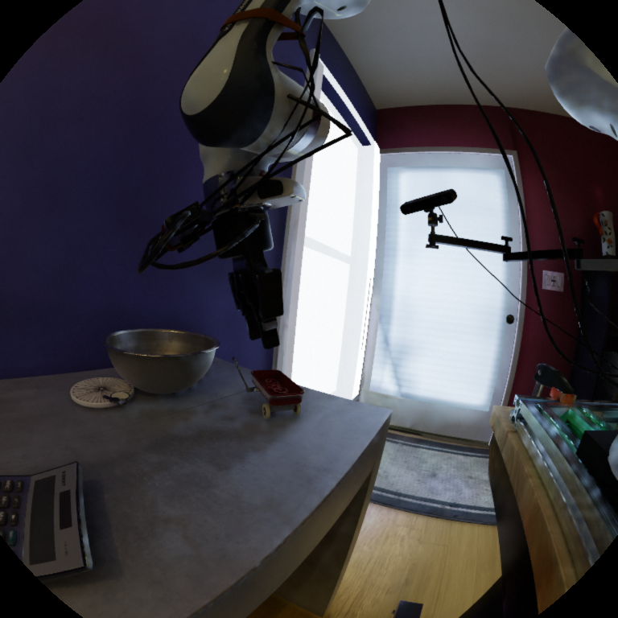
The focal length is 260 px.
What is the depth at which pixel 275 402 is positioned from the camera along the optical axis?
30.9 centimetres

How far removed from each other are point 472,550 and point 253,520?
113.7cm

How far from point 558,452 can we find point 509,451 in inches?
3.98

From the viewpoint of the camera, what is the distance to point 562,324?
3.738 ft

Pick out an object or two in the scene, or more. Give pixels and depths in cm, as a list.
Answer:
- white round coaster (85,392): 26.3 cm
- silver metal bowl (148,355): 28.2 cm

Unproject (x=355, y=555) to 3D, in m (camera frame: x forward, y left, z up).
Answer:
(0.656, -0.170, -0.905)

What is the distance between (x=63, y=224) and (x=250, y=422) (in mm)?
458

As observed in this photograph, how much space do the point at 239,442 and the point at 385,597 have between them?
2.831 feet

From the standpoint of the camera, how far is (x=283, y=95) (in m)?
0.178

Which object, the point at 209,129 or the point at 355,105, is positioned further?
the point at 355,105

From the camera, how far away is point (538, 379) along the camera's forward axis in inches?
11.76

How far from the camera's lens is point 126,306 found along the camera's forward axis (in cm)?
44.3

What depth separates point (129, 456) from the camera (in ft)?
0.606

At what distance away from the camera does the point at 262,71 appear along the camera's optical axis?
0.147m

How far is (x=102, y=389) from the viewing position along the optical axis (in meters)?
0.287

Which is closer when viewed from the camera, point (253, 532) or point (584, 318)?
point (253, 532)

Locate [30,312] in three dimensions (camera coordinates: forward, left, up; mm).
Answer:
(264, 468, -6)

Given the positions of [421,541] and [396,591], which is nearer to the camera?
[396,591]
